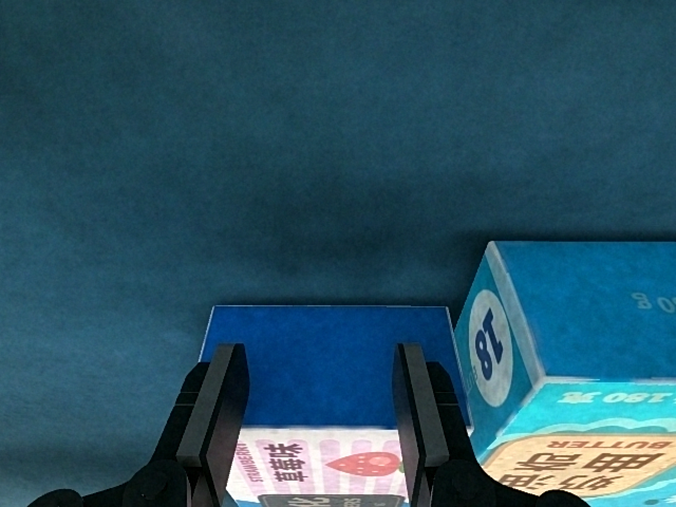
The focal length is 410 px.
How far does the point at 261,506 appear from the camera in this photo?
206mm

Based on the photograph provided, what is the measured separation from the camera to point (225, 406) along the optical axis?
104 millimetres

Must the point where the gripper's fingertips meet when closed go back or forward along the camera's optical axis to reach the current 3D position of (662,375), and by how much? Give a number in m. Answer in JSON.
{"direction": "back", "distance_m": 0.018}

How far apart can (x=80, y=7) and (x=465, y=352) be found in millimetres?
158

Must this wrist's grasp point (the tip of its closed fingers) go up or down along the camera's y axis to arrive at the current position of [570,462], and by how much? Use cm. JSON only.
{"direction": "down", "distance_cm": 3.9}

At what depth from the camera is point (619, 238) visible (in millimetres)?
137

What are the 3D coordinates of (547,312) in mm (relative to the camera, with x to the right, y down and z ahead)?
(59, 16, 115)

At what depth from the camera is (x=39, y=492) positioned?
37.9cm

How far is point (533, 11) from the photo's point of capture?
0.290 ft

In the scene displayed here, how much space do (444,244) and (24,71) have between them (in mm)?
125

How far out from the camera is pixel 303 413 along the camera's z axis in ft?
0.442

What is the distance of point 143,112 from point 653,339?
0.487 ft

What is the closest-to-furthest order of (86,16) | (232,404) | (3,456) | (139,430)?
(86,16) < (232,404) < (139,430) < (3,456)

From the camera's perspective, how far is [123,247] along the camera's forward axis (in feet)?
0.466

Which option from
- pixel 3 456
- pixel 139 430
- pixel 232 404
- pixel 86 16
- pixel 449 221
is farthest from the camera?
pixel 3 456

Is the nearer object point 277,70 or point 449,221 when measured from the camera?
point 277,70

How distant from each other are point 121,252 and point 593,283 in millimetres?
154

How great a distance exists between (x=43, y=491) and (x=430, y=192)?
45.6cm

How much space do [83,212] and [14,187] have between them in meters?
0.019

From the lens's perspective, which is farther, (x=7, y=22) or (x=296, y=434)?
(x=296, y=434)

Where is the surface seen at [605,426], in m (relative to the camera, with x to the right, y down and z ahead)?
(0.081, 0.052, 0.124)

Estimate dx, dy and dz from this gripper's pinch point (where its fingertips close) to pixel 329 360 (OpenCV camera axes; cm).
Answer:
(0.2, 0.2, 2.5)

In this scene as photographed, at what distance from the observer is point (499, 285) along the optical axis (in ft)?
0.424

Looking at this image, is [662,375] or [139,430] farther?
[139,430]

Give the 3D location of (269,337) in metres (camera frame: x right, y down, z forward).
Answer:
(-0.026, 0.032, 0.155)

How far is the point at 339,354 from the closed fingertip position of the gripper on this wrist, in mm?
28

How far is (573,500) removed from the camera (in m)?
0.080
